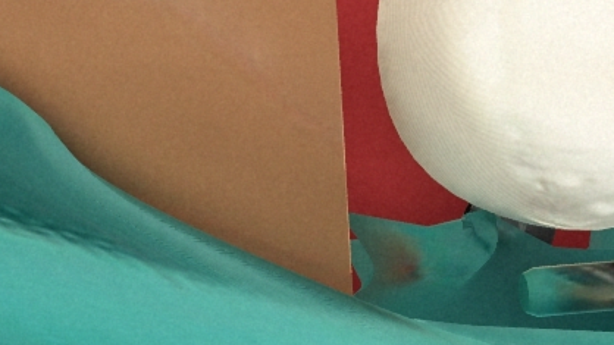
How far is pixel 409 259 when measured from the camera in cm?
36.1

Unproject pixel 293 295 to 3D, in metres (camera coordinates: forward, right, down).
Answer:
(0.298, -0.002, 0.020)

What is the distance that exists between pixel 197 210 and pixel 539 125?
70 millimetres

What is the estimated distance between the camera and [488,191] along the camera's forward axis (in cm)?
33.5

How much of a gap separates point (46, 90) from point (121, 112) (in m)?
0.015

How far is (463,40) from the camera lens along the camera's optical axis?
12.13 inches

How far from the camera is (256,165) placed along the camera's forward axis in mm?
341

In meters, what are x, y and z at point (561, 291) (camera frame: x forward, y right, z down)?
(0.367, 0.052, 0.024)

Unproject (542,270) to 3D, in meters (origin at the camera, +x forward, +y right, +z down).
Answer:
(0.369, 0.048, 0.020)

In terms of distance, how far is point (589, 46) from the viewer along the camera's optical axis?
0.988ft

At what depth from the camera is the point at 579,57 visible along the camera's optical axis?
0.301 metres

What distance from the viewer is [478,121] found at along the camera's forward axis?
0.315 m

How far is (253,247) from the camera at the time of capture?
33.9cm

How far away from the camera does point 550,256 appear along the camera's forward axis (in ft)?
1.229
